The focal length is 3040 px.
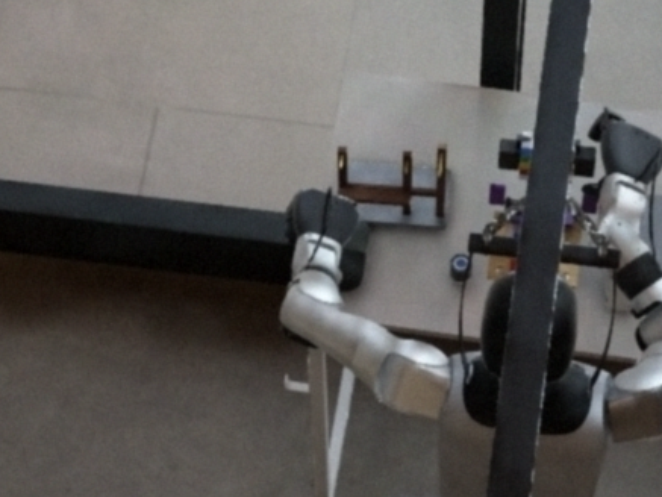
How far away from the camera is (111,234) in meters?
4.952

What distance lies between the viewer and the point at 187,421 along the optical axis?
4.896m

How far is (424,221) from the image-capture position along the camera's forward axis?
4.206 meters

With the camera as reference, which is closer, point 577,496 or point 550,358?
point 550,358

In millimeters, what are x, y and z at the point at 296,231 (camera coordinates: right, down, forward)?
(-46, -23, 4033)

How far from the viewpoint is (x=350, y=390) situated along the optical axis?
190.62 inches

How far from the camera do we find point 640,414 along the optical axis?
11.991 ft

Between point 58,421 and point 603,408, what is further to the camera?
point 58,421

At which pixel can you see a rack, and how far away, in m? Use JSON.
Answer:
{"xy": [397, 191], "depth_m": 4.161}

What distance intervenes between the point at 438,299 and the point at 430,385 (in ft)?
1.646

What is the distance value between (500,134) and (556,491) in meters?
0.722

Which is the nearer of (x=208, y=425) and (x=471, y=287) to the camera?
(x=471, y=287)

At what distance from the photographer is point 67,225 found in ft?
16.230

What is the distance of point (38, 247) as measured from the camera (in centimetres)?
502.8

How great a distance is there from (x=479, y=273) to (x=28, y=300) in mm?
1090

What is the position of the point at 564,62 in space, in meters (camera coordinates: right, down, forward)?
(0.229, -0.182, 2.985)

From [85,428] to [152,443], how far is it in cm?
11.1

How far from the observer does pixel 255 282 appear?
5021 millimetres
